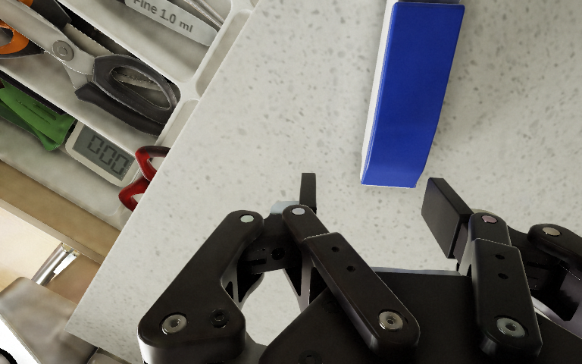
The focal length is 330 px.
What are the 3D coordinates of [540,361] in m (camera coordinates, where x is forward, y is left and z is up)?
(0.071, -0.054, -0.039)

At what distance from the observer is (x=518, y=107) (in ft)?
0.63

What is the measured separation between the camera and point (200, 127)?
21.1cm

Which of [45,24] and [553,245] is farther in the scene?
[45,24]

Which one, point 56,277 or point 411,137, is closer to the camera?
point 411,137

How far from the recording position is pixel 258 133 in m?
0.21

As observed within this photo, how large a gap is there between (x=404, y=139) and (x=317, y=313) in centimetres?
11.8

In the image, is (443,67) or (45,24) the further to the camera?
(45,24)

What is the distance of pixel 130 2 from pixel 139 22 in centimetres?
2.4

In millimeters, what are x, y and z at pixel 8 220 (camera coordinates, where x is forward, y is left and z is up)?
(1379, 1185, -161)

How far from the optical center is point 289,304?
0.27 meters

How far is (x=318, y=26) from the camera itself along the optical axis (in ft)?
0.60

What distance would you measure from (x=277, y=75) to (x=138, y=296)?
0.704ft

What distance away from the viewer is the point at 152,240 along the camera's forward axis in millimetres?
250

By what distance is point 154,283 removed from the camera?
268mm

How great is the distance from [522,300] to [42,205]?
41.8 centimetres

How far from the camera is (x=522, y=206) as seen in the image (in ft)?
0.71

